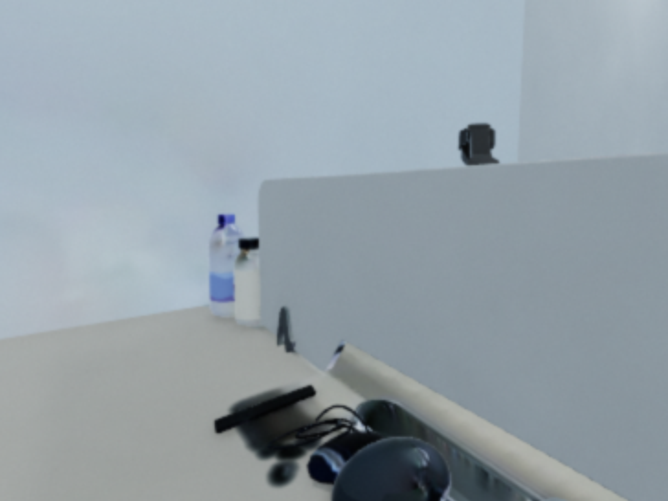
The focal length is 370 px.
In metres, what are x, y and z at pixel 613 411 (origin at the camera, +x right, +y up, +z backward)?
(0.161, -0.092, -0.206)

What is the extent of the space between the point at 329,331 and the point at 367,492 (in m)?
0.21

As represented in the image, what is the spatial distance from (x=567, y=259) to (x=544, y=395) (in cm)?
9.3

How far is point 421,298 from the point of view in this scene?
32.8 cm

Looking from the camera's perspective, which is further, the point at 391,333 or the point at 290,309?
the point at 290,309

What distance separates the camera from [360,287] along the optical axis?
404 millimetres

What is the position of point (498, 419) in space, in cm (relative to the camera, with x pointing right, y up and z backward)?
(12.2, -12.3, -27.2)

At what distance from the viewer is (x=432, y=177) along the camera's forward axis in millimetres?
303

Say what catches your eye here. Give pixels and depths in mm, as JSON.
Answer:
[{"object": "black mouse", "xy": [371, 474], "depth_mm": 278}, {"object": "black bar", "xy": [250, 415], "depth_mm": 406}, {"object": "drink bottle", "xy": [252, 276], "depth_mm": 659}]

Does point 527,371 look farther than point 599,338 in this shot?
Yes

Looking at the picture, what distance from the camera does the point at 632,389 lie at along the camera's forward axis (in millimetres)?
197

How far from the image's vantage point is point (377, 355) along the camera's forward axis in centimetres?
39.1

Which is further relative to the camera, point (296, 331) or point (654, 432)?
point (296, 331)

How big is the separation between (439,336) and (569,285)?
12.1 centimetres

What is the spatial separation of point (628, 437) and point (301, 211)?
1.308 ft

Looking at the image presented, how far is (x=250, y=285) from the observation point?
661 mm

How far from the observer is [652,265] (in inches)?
7.15

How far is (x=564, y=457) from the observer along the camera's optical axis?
9.19 inches
